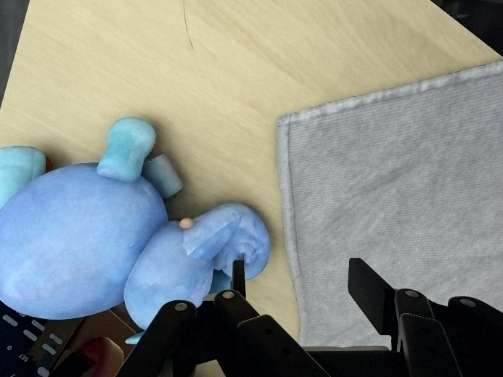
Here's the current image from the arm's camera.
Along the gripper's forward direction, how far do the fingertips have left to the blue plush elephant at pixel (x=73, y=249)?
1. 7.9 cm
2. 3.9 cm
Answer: 2
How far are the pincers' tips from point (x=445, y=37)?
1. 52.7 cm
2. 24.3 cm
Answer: 2
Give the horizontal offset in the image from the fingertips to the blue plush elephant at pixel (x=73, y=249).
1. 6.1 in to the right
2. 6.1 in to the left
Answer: 2
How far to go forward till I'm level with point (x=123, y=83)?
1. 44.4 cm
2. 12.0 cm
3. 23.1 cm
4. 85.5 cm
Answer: 2
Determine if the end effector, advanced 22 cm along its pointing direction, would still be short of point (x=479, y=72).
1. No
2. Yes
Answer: 1
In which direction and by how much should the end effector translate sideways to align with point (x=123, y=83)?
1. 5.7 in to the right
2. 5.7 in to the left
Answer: 2
